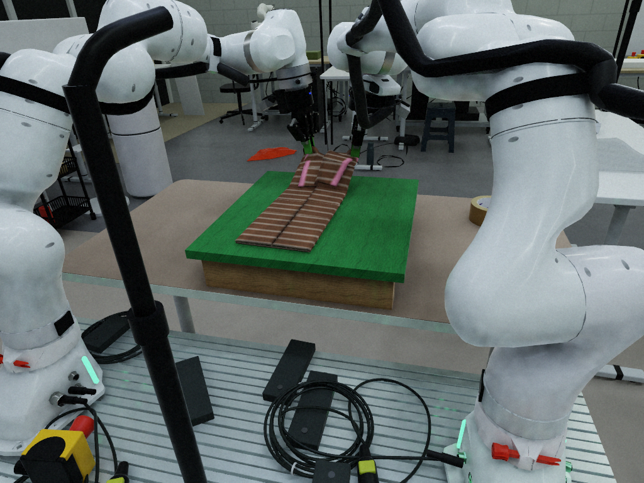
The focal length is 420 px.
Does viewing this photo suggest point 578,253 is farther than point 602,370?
No

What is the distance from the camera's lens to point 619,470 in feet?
4.775

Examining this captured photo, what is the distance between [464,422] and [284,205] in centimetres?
59.5

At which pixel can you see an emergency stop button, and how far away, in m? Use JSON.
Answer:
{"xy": [66, 456], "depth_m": 0.627}

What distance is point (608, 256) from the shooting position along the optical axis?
0.478 metres

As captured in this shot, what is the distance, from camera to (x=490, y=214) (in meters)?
0.501

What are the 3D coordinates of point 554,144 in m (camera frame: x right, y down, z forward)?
(0.248, -0.104, 0.452)

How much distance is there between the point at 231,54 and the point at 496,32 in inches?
26.64

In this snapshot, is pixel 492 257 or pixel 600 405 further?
pixel 600 405

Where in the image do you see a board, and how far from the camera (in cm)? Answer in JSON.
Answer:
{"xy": [373, 211], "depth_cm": 98.5}

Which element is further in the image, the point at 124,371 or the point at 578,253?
the point at 124,371

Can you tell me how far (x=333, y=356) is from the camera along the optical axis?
908 mm

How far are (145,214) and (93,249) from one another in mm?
212

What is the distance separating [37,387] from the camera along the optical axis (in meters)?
0.730

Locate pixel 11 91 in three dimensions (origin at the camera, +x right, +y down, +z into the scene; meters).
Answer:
(-0.455, -0.220, 0.621)

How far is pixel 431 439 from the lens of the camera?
726 millimetres

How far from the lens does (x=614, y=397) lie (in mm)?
1722

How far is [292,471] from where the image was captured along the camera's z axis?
0.658 metres

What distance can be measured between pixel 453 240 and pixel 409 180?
0.209 m
